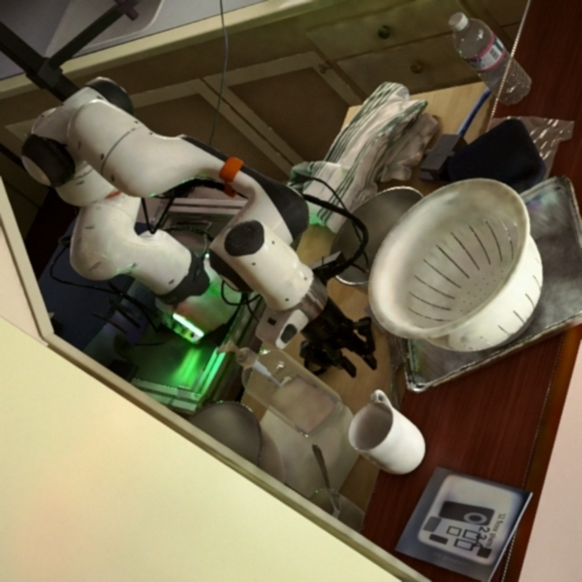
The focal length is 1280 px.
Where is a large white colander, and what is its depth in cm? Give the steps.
Location: (499, 321)
Edges: (439, 346), (481, 178)
Size in the image = √((481 - 439)² + (346 - 178)²) = 173 px
Actual size ≈ 25.5 cm
Depth = focal length × actual size / size in the image = 1280 × 25.5 / 173 = 188.7 cm
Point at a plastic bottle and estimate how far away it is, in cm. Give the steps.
Location: (476, 38)
Edges: (476, 74), (506, 49)
Size in the image = √((506 - 476)² + (74 - 49)²) = 39 px
Actual size ≈ 6.3 cm
Depth = focal length × actual size / size in the image = 1280 × 6.3 / 39 = 206.8 cm
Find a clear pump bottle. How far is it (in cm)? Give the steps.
Location: (288, 396)
Edges: (260, 404), (295, 360)
Size in the image = √((295 - 260)² + (404 - 360)²) = 56 px
Actual size ≈ 9.6 cm
Depth = focal length × actual size / size in the image = 1280 × 9.6 / 56 = 219.4 cm
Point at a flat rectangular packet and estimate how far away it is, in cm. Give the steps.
Location: (446, 511)
Edges: (441, 567), (483, 479)
Size in the image = √((483 - 441)² + (567 - 479)²) = 98 px
Actual size ≈ 13.6 cm
Depth = focal length × actual size / size in the image = 1280 × 13.6 / 98 = 177.6 cm
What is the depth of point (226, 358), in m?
2.629
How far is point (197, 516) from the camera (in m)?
1.388
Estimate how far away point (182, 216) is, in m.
3.033
